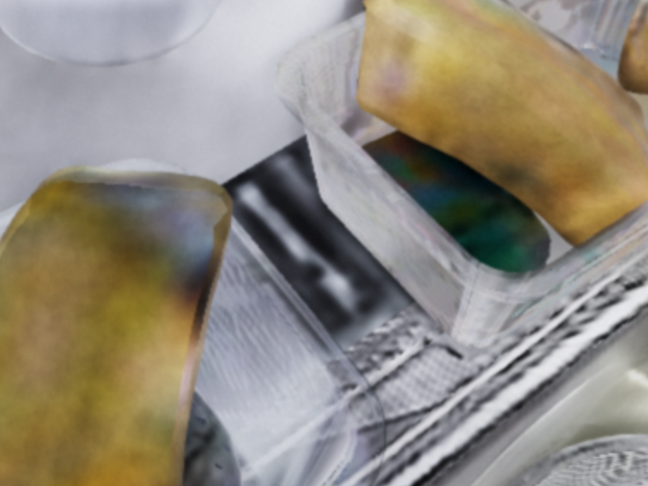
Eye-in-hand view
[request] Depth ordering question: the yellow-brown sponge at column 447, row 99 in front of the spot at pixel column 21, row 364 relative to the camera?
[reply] No.
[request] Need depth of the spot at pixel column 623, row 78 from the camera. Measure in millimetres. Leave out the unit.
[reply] 294
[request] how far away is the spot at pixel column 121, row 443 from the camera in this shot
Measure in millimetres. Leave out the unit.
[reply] 187
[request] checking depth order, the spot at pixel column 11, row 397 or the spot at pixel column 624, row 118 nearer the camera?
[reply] spot at pixel column 11, row 397
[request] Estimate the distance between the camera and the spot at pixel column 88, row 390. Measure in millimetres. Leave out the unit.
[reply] 186
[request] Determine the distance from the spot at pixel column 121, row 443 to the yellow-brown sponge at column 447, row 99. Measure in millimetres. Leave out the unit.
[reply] 141
